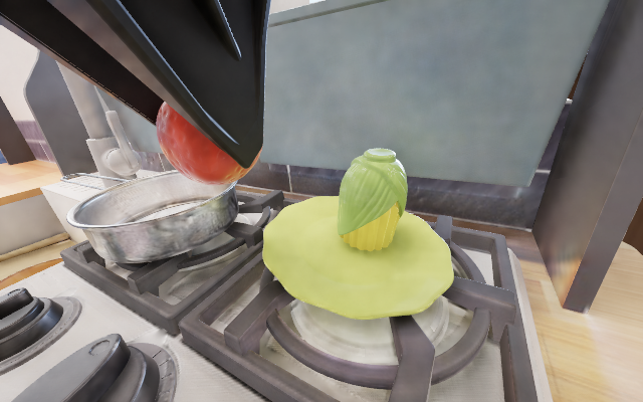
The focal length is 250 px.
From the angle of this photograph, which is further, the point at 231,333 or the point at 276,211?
the point at 276,211

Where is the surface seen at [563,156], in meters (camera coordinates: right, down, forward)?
(0.154, -0.029, 0.158)

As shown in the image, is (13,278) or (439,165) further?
(13,278)

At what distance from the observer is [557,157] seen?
0.168 m

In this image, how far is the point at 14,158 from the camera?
59.1cm

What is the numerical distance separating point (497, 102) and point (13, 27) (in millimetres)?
205

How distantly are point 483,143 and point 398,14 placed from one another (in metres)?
0.095

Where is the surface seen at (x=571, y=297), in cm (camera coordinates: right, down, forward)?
(12.8, 5.0, 12.8)

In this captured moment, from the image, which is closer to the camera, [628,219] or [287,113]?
[628,219]

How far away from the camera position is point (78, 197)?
34.6 centimetres

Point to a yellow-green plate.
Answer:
(334, 285)

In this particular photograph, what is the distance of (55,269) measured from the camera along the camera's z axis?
6.94 inches

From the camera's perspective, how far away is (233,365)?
0.098m

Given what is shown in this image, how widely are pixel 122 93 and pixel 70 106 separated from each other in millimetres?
503

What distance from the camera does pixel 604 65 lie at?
126 millimetres

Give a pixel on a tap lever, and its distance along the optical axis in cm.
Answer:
(128, 164), 32.5 cm

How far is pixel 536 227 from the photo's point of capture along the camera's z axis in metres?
0.186

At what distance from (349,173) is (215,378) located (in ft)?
0.345

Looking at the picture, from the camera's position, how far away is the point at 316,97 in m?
0.198
